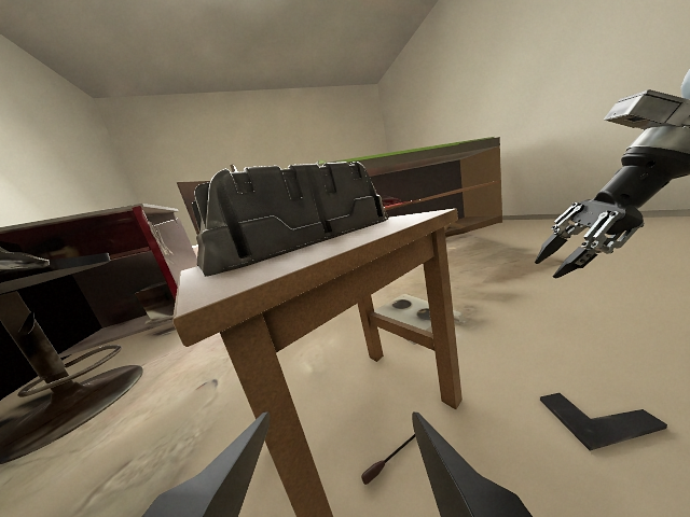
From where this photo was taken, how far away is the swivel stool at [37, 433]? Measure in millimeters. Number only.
670

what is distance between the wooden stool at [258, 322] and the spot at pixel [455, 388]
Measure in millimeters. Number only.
497

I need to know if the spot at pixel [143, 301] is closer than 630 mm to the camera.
No

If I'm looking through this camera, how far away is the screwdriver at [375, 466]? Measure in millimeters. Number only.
395

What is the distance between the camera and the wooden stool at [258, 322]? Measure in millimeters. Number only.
187

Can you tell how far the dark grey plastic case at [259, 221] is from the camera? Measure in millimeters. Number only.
286

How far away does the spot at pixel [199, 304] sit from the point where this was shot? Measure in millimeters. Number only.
155

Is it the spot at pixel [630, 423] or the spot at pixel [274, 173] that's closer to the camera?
spot at pixel [274, 173]

